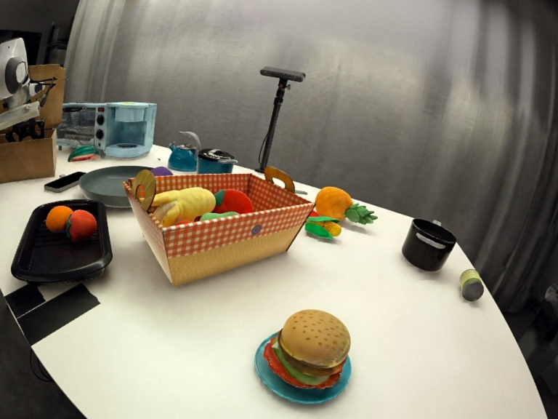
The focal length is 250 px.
Camera distance of the red checkered basket at column 285, row 218? 38.0 cm
Please tell me the depth of the toy burger at column 304, row 343 as seen from the camera. 18.8 cm
what depth is point column 354, row 44 at 113.9 cm
How far is the toy corn at column 333, row 229 from me, looking through this camera? 51.9 cm
